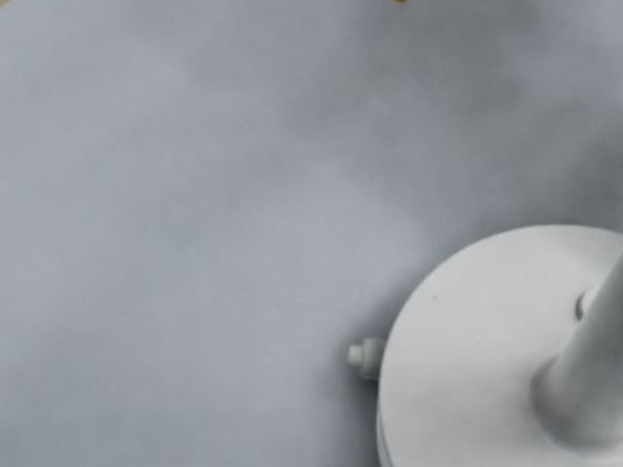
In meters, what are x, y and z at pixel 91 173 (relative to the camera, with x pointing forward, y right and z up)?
(0.270, -0.074, 0.020)

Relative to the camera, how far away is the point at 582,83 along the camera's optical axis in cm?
27.7

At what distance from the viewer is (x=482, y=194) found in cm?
25.8

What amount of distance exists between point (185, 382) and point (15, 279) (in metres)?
0.066

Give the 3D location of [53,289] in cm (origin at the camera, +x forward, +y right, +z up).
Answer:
(24.9, -8.1, -1.7)

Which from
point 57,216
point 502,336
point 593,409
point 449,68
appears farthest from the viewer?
point 449,68

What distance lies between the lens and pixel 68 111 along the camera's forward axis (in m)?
0.283

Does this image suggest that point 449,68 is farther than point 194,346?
Yes

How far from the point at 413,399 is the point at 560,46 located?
0.153 m

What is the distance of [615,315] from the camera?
14.0 cm

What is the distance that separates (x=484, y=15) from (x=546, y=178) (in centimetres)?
7.2

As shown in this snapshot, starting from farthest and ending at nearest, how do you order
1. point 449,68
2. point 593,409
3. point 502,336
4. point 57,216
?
point 449,68 → point 57,216 → point 502,336 → point 593,409

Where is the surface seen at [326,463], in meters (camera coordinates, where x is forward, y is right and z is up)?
(0.220, 0.004, -0.063)

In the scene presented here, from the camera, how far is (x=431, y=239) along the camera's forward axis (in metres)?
0.251

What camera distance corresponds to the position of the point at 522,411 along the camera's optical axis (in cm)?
19.3

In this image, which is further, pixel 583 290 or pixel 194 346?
pixel 194 346

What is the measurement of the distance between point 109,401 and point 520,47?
7.22 inches

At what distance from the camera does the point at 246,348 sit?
0.777ft

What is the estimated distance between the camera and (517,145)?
10.49 inches

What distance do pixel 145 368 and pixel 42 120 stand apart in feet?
0.337

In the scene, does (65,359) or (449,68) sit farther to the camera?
(449,68)

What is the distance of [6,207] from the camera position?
0.265m
